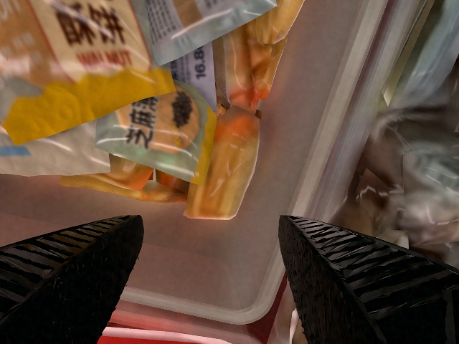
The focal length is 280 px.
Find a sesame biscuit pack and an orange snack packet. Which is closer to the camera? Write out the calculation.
Sesame biscuit pack: at (162, 124), depth ≈ 20.7 cm
Orange snack packet: at (216, 196), depth ≈ 23.6 cm
Depths: 20.7 < 23.6
Answer: sesame biscuit pack
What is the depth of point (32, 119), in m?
0.18
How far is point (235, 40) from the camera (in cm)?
20.7
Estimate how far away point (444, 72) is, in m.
0.14
